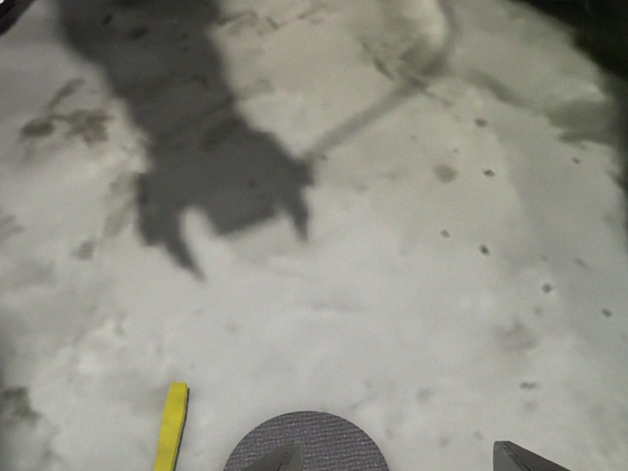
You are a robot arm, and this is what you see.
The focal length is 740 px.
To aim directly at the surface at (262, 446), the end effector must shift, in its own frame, down.
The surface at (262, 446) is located 338 mm from the end effector's fingertips.
